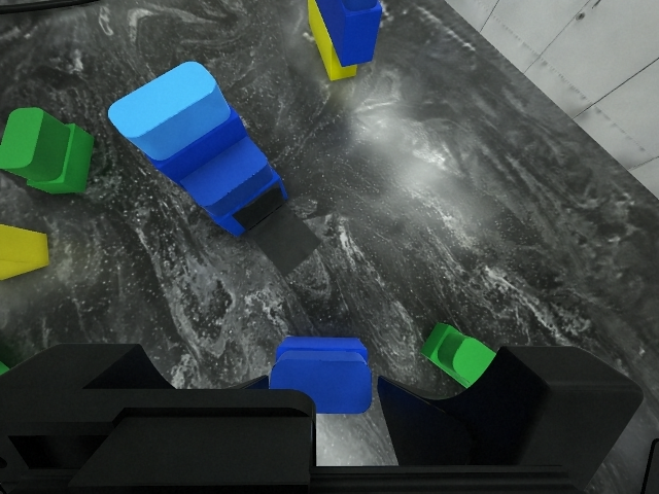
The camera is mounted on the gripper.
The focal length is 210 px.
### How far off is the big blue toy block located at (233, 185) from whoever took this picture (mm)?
approximately 149 mm

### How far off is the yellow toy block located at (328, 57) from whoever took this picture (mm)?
approximately 226 mm

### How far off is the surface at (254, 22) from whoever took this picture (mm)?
approximately 261 mm

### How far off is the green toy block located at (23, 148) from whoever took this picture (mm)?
approximately 172 mm

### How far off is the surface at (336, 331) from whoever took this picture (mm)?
approximately 183 mm

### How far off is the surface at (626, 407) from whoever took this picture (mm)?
approximately 40 mm

